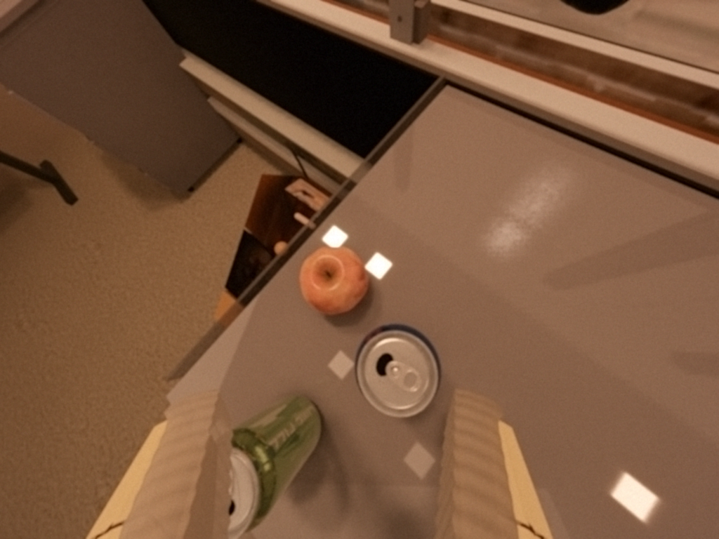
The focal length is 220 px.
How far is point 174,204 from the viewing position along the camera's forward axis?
155.3 centimetres

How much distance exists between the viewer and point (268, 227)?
0.822 m

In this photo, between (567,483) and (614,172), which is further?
(614,172)

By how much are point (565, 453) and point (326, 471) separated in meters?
0.248

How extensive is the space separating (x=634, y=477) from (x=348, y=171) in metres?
0.841

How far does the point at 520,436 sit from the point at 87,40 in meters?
1.791

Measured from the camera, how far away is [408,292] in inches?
11.16

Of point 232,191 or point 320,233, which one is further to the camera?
point 232,191

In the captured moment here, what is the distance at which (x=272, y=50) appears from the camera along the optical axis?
645 mm

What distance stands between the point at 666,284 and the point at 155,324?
1.932 metres

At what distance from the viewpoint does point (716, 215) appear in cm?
24.9

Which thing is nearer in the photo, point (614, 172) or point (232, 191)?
point (614, 172)

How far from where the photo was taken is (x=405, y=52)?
366 mm

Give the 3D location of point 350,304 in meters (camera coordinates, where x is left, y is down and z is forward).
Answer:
(0.010, 0.039, 0.242)

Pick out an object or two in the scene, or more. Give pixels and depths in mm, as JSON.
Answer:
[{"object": "blue soda can", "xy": [412, 373], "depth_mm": 152}, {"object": "apple", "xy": [343, 271], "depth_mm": 232}]

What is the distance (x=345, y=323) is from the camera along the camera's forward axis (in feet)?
0.941

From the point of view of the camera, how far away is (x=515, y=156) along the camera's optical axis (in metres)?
0.307

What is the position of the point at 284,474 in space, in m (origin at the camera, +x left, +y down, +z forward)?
(0.058, 0.158, 0.170)
